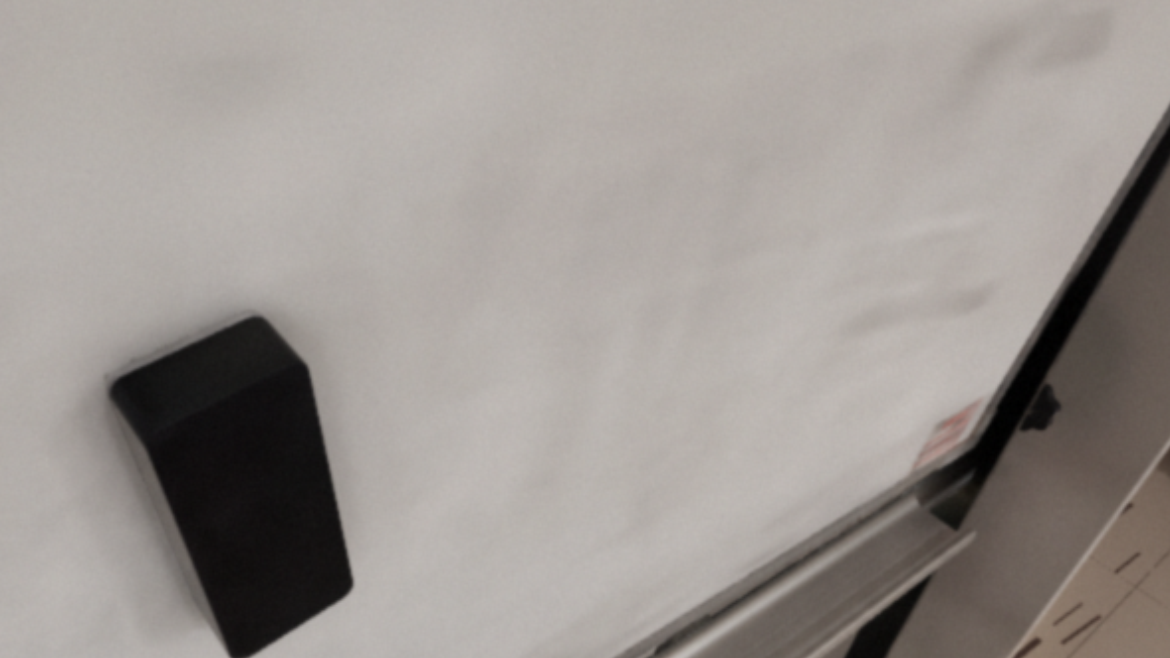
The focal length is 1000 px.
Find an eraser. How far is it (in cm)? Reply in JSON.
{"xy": [252, 456], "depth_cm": 29.4}
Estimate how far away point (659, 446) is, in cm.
54.5
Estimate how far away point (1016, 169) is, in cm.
65.9
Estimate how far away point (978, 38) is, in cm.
51.4
